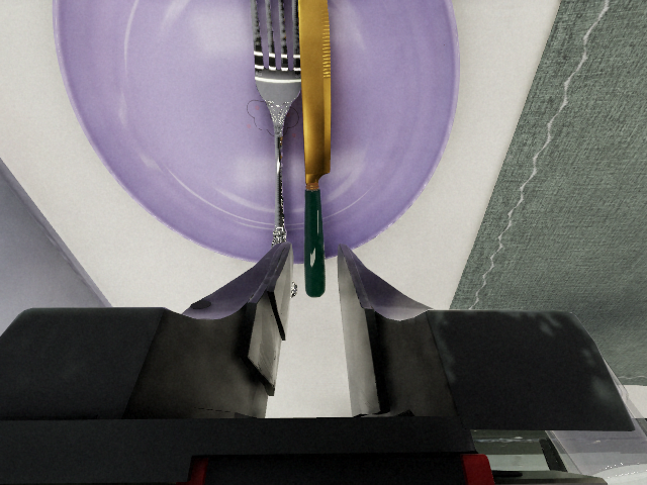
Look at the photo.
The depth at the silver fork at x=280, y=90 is 16.2cm.
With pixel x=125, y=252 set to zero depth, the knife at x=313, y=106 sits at -8.8cm.
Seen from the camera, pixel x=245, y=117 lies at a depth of 17.5cm.
